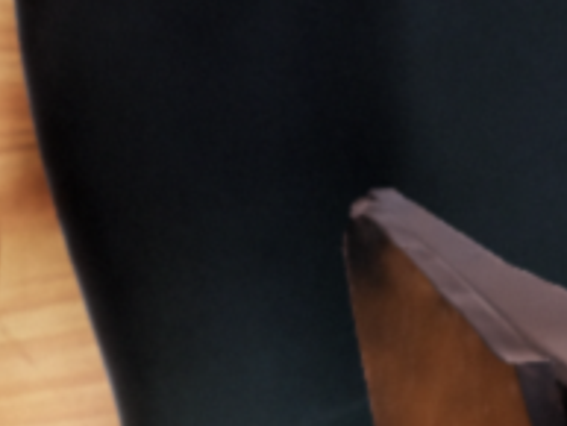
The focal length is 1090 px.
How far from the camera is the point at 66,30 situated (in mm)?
143

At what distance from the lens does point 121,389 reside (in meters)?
0.17

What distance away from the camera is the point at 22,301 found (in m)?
0.17

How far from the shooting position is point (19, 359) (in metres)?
0.17

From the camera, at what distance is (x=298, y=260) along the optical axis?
0.543 ft

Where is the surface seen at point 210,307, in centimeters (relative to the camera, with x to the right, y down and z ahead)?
(-1.1, 1.4, 16.6)

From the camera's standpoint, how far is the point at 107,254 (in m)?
0.16

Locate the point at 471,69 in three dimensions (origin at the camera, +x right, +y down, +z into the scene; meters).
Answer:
(0.027, -0.021, 0.157)

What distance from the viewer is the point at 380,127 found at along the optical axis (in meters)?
0.16

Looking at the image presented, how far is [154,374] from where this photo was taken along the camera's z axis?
168 millimetres

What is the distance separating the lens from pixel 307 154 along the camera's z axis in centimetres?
15.8

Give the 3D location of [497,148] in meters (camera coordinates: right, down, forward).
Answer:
(0.031, -0.010, 0.164)
